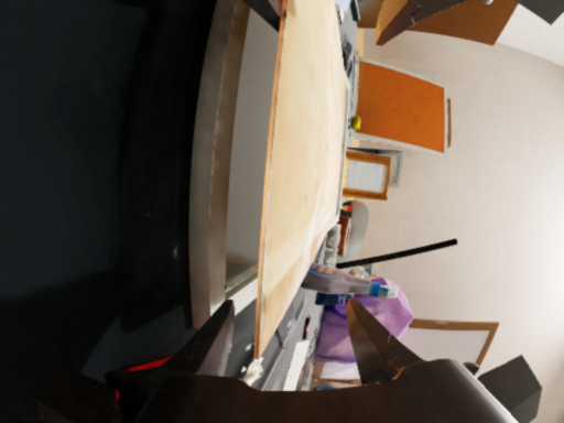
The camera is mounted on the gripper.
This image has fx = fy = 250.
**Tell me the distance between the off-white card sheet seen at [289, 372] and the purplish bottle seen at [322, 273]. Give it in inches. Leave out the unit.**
12.2

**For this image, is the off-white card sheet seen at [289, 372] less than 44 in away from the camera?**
Yes

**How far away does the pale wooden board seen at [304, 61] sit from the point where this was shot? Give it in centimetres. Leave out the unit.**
14.3

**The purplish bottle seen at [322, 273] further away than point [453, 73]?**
No

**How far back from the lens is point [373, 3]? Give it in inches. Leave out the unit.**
30.5

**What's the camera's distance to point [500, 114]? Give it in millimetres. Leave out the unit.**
1042

